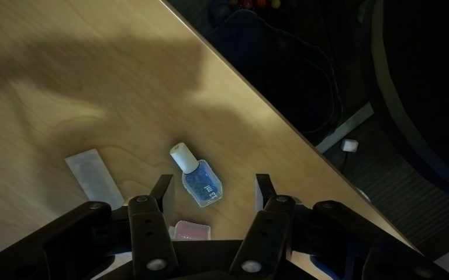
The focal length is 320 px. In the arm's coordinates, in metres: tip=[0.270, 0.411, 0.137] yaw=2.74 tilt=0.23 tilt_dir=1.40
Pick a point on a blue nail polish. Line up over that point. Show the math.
Blue nail polish: pixel (203, 180)
Going straight down, the gripper lands at: (211, 106)
Gap right in the image ≈ -0.010 m
Gap up in the image ≈ -0.068 m
Image right, in the arm's axes = (cos(yaw), sin(yaw)) = (cos(2.74), sin(2.74)) = (-0.920, 0.391)
Image up, in the arm's axes = (-sin(yaw), cos(yaw)) = (-0.391, -0.920)
Move = gap right × image right + gap up × image up = -0.010 × (-0.920, 0.391) + (-0.068) × (-0.391, -0.920) = (0.036, 0.059) m
New position = tip + move = (0.270, 0.411) + (0.036, 0.059) = (0.306, 0.470) m
Length of the move = √(0.036² + 0.059²) = 0.069 m
Lined up before moving (within 0.02 m)? 0.069 ≥ 0.02, so no
